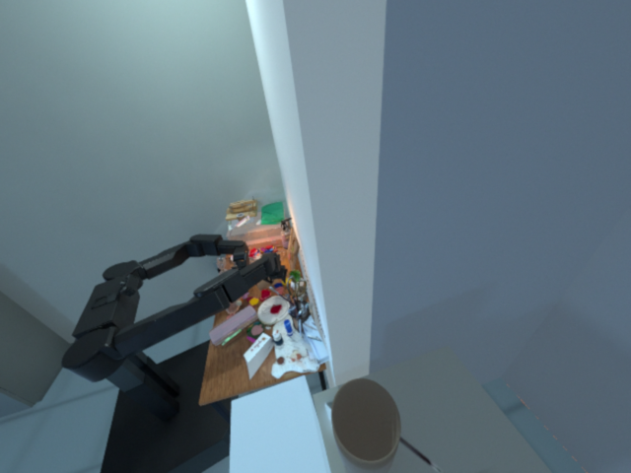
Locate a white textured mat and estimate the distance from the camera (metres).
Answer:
(298, 343), 0.913 metres

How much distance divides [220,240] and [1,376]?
5.422 feet

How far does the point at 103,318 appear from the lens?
0.772 meters

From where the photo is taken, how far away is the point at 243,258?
46.76 inches

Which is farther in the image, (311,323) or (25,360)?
(25,360)

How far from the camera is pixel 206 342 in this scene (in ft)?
5.065

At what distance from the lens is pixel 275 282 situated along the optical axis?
1.214 m

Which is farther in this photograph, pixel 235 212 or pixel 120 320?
pixel 235 212

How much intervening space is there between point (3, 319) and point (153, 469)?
1459mm

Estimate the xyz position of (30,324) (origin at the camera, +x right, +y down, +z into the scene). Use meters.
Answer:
(-2.037, 0.630, 1.611)

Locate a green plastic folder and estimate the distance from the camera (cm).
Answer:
[268, 214], 148.3 cm

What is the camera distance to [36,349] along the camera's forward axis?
63.59 inches

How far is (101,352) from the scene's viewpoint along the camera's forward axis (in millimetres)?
682

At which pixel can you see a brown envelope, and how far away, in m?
(292, 262), 1.232 m

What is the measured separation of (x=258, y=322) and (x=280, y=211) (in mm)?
762

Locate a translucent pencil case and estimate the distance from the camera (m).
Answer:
(239, 323), 0.979 m

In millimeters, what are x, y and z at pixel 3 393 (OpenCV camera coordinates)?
(-1918, 967, 1387)

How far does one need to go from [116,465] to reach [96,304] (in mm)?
873

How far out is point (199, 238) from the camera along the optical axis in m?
1.237

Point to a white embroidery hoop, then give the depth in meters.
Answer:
[276,300], 1.100 meters

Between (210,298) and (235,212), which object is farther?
(235,212)

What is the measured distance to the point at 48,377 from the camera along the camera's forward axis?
1.643 meters
